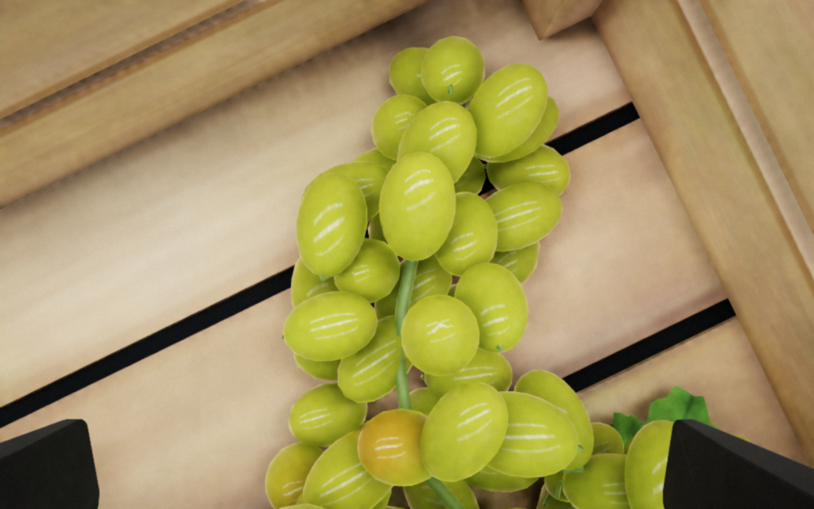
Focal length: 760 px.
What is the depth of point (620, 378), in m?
0.254
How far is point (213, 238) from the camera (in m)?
0.255
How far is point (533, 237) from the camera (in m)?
0.221
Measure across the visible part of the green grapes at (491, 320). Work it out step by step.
Actual size ≈ 12.3 cm
Edge pixels: (491, 74), (491, 491)
Size in pixels = 491 - 74 = 417 px
